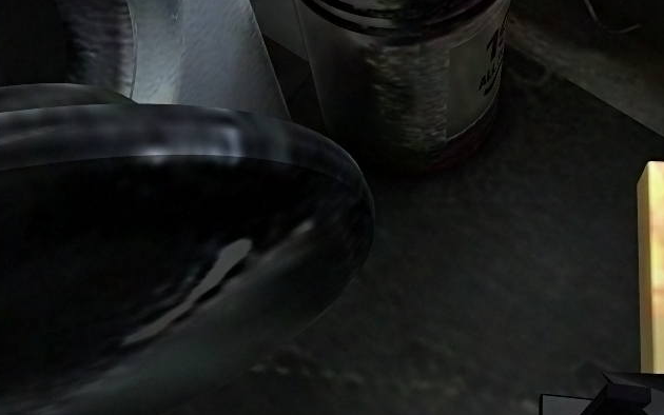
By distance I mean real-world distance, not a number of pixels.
Straight-line distance, the spot at [69, 245] to the spot at [26, 389]: 17.5 centimeters.
The distance between the camera and the spot at [26, 389] comes out to 56.9 centimeters.
The estimated depth of the spot at [519, 119] from the camera is 122.8 centimeters.
In camera coordinates, the spot at [69, 245] has a depth of 43.8 centimeters.
Seen from the camera, the spot at [435, 85] lies at a depth of 99.2 centimeters.
The estimated depth of the spot at [420, 109] from the camera is 103.5 centimeters.
The spot at [81, 342] is at a depth of 53.9 centimeters.
Going straight from the spot at [435, 85] to the spot at [81, 342] covers 56.8 centimeters.
